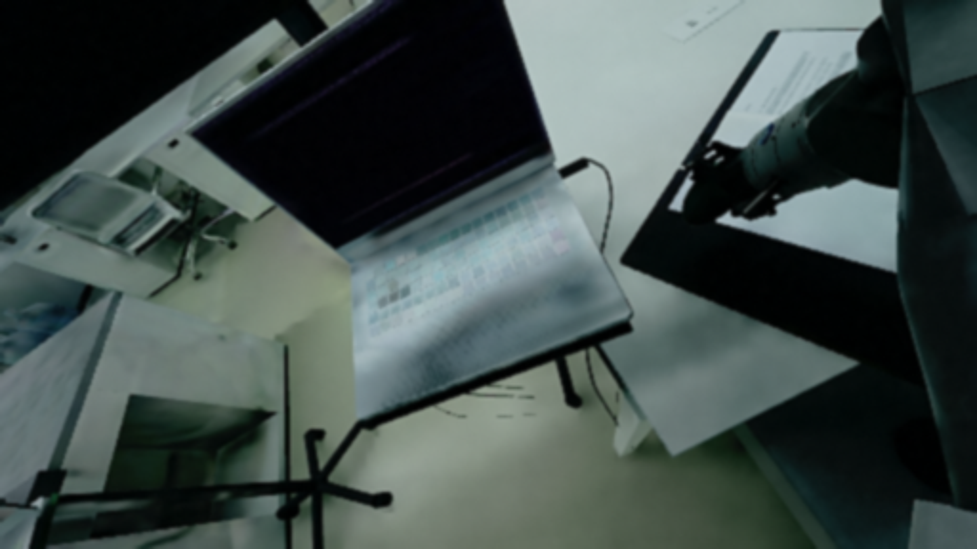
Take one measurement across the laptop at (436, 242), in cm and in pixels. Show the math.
Physical size ≈ 37.6 cm
Edge pixels: (325, 32), (502, 367)
Apparent size = √((502 − 325)² + (367 − 32)²) = 379 px
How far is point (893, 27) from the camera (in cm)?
12.0
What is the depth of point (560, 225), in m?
0.42
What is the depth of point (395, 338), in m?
0.44
